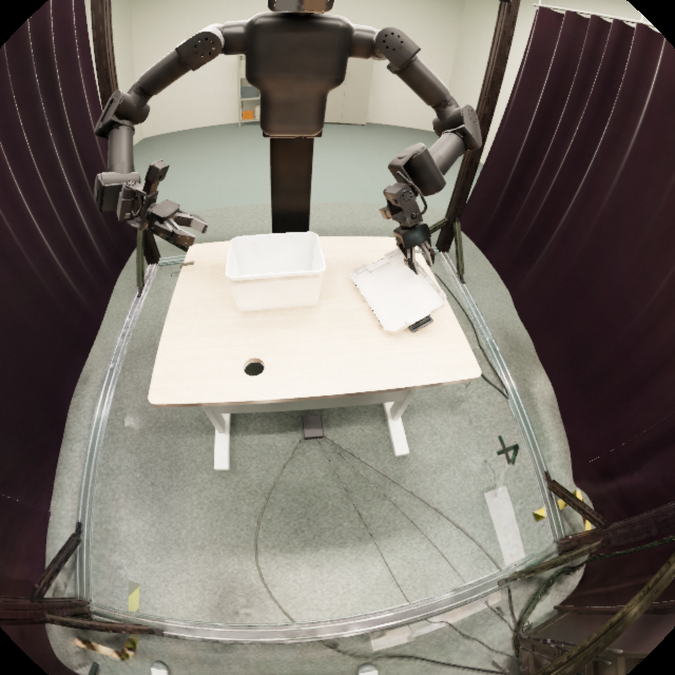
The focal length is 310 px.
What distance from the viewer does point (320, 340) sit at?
2.391 feet

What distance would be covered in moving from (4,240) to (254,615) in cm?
177.3

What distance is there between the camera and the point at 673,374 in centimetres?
68.6

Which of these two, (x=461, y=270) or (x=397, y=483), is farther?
(x=461, y=270)

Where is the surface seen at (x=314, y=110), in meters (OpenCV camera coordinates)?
(-0.060, -0.602, 0.655)

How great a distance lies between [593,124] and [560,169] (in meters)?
0.379

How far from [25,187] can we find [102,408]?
117.1cm

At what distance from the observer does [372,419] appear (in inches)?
50.44

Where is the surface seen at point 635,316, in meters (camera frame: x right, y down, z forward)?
(1.361, -0.094, 0.925)

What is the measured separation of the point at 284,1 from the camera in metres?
0.358

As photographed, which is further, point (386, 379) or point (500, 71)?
point (500, 71)

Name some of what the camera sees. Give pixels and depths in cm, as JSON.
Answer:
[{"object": "white storage box", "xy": [281, 277], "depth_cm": 69.0}, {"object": "white box lid", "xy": [398, 284], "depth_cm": 82.6}]

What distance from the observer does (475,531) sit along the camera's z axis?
97.9 cm

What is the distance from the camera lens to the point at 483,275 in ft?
6.574

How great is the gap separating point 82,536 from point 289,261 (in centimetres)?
139.1

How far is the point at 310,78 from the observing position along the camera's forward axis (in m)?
0.564

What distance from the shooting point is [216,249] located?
0.927 m

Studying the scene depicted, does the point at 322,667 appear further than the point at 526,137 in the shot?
No
